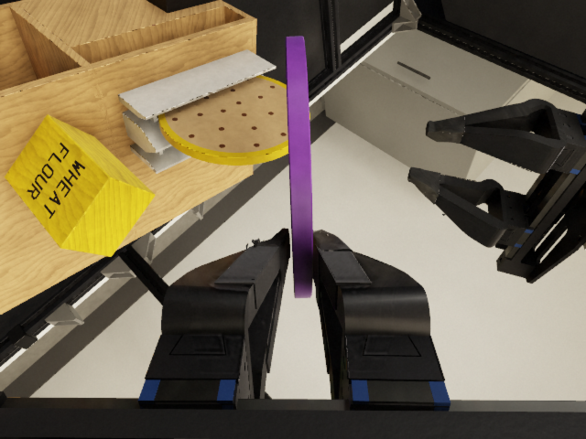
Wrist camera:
1. From the camera, how far is the flour at (57, 156) (cm)? Roughly is fine. Format: JSON
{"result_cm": 26}
2. How far does the camera sit from the spot at pixel (195, 336) (cm)? Roughly is fine. Format: JSON
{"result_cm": 10}
3. between the spot at pixel (223, 68) and the crispbread at (296, 179) which is further from camera
Format: JSON
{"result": "spot at pixel (223, 68)"}
